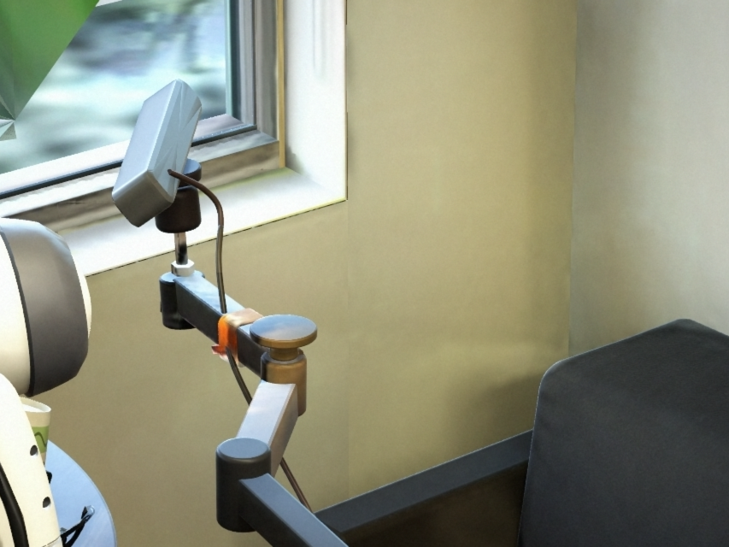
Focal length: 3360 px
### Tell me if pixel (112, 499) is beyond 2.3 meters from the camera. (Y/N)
Y

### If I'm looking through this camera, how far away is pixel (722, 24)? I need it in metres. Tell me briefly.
The camera is 3.72 meters from pixel (722, 24).

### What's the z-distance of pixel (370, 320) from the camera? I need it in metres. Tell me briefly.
Pixel (370, 320) sits about 3.88 meters away.

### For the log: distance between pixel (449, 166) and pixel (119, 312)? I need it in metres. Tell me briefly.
About 0.46 meters, straight-line.

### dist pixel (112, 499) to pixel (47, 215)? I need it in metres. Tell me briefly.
I get 0.32 meters.

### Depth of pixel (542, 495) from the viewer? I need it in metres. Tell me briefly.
Looks like 3.66 meters.

